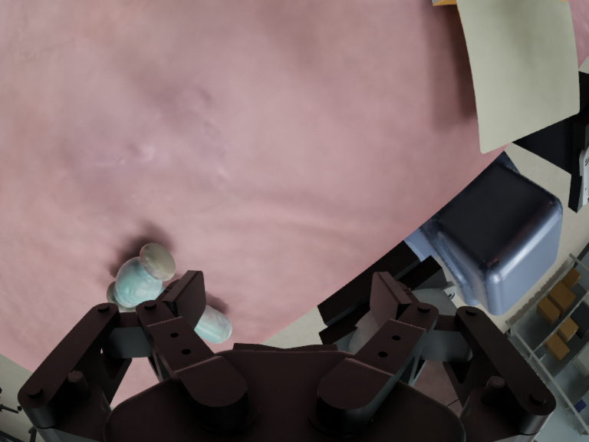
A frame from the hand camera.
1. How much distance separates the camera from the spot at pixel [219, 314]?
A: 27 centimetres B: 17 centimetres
A
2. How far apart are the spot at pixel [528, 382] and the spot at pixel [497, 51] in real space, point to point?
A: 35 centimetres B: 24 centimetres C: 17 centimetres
B
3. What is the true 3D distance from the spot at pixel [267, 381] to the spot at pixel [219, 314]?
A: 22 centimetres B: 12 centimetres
A
